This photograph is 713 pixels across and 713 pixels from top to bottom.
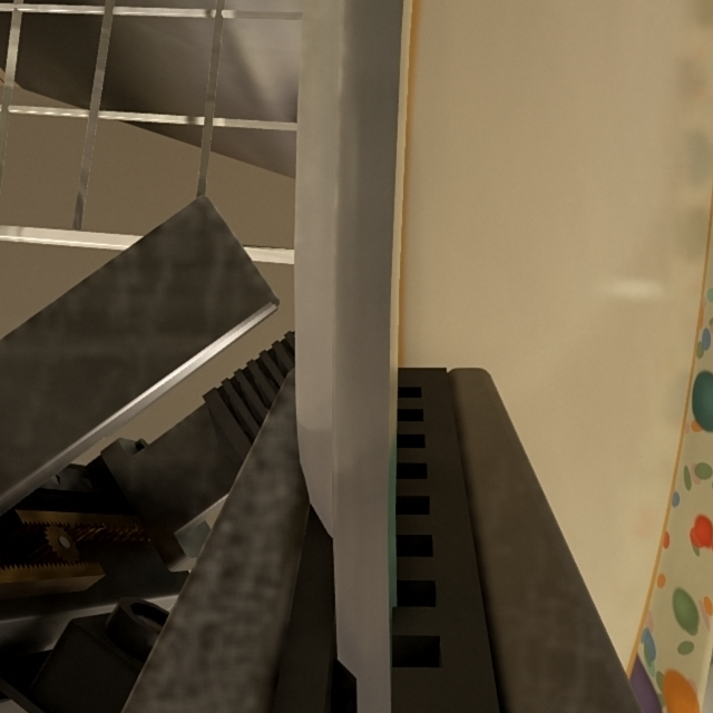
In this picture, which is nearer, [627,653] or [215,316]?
[215,316]

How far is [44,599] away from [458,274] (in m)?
0.135

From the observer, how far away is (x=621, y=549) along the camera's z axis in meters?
0.189

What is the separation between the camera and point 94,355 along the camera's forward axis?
0.147 metres

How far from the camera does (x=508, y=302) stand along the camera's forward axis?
0.329 feet

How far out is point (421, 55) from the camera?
2.87 inches

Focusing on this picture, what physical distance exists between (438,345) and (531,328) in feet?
0.101

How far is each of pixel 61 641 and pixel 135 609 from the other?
1.6 cm

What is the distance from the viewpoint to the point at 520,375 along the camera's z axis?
4.24 inches

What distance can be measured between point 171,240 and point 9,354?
0.033 m

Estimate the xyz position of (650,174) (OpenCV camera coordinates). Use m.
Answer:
(0.057, -0.035, 0.172)

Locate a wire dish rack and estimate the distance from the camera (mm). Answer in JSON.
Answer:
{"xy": [25, 236], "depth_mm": 402}

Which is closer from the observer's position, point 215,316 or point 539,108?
point 539,108

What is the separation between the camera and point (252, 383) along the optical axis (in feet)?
0.738

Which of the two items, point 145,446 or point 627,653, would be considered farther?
point 145,446

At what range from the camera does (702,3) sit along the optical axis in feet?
0.690

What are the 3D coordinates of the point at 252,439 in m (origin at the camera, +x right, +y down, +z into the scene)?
(-0.026, 0.021, 0.222)

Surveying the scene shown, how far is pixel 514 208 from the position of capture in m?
0.099
